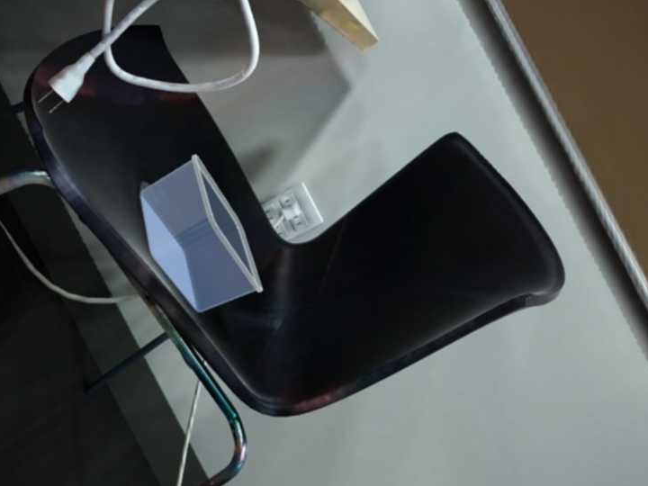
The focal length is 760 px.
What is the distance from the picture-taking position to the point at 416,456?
4.341 ft

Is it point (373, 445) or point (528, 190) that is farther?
point (373, 445)

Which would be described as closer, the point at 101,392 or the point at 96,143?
the point at 96,143

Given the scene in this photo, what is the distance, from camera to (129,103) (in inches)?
36.56

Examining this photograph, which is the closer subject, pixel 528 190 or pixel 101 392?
pixel 528 190

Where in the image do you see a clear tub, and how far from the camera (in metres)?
(201, 229), 0.780 metres

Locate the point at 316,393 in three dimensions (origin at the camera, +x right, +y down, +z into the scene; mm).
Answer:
(-8, 158, 799)

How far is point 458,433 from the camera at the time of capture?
130.4 centimetres

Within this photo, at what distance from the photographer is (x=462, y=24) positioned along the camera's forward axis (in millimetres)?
1218

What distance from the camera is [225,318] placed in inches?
36.86

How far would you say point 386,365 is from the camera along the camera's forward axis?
2.494 feet

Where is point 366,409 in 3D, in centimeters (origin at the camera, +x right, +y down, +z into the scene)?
(7.4, 28.8, 133.0)

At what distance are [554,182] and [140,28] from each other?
26.65 inches

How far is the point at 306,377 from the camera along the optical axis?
83.6cm

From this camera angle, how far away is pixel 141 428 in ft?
4.641

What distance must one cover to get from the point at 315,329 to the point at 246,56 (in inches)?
22.72

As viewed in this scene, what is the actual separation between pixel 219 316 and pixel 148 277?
0.232m

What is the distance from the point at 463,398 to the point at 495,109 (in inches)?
19.00

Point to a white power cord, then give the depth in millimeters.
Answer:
(67,76), 567 millimeters
